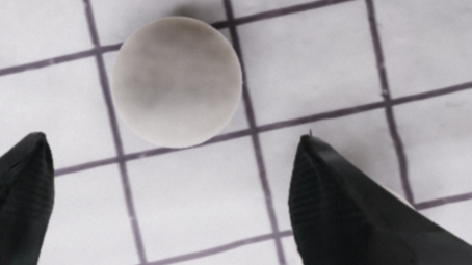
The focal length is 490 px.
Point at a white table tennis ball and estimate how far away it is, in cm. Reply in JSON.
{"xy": [189, 100], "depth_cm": 13.1}
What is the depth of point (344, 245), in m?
0.090
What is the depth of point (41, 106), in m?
0.172
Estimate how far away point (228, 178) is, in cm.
17.2
